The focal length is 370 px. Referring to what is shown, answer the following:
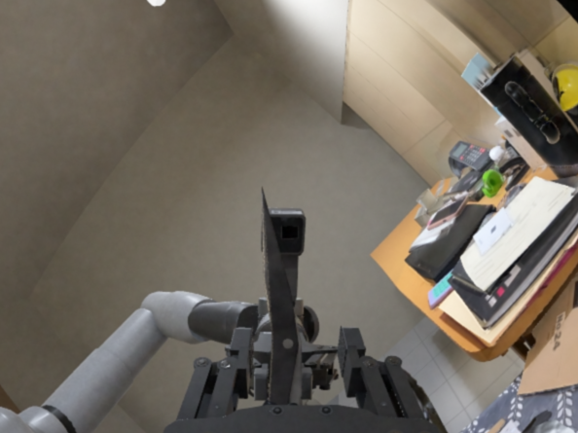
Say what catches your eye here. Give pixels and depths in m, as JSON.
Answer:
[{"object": "dark grey keypad machine", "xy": [465, 154], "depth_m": 1.025}]

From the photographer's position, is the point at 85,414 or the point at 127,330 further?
the point at 127,330

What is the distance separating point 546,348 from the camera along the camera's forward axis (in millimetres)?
380

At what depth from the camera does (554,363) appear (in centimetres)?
34.9

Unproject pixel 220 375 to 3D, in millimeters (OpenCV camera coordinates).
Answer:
(-27, 61, 133)

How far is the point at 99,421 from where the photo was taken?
466 millimetres

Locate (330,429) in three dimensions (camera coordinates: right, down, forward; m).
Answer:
(0.013, 0.068, 0.104)

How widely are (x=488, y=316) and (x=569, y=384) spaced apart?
160 mm

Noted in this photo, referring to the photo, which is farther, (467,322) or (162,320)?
(162,320)

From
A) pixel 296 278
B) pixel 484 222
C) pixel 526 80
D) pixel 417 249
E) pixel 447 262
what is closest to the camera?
pixel 296 278

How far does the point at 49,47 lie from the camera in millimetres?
1444

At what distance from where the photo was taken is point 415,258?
37.71 inches

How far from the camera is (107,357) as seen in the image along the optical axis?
52.4 centimetres

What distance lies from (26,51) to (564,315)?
2103 millimetres

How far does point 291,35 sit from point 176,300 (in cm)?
153.9

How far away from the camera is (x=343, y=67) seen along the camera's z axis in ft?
5.052

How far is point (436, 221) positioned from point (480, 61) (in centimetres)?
47.6

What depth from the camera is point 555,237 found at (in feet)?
1.389
